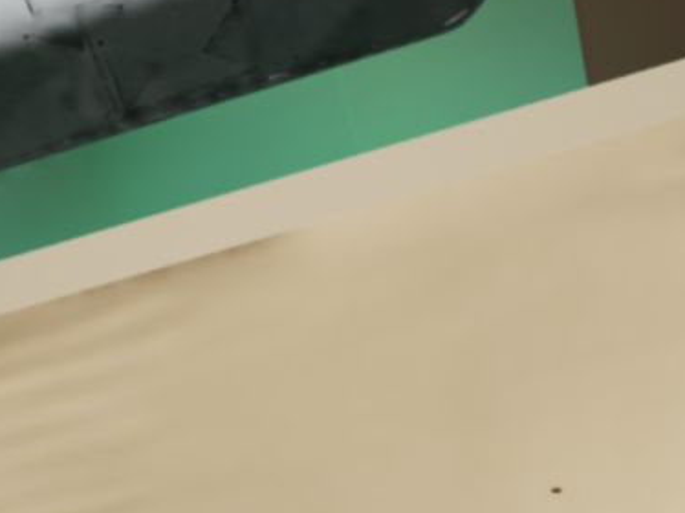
The scene depth at the spot at pixel (50, 369) is 13 centimetres.
The camera sees the spot at pixel (478, 341) at a depth of 13 centimetres.
From the spot at pixel (367, 327) to the spot at pixel (17, 356) it is 6 centimetres.
The distance separating the spot at pixel (50, 369) and the spot at pixel (2, 392) is roughly 1 centimetre.
